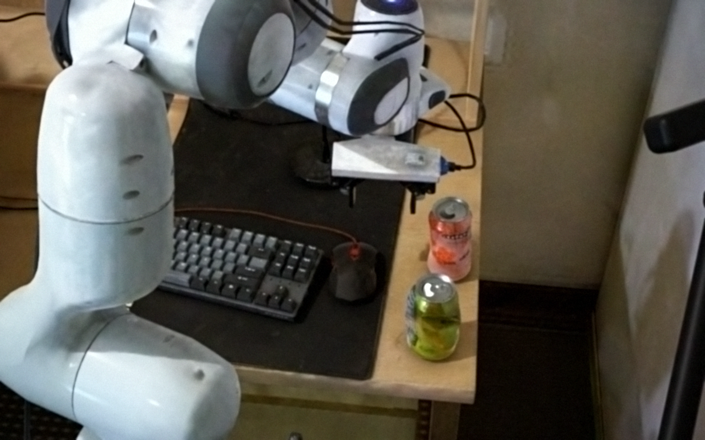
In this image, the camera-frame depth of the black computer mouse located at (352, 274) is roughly 1.5 m.
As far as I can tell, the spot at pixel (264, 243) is 1.6 m from the camera.
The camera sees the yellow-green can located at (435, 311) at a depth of 1.4 m.
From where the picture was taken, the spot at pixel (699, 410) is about 1.6 m away.
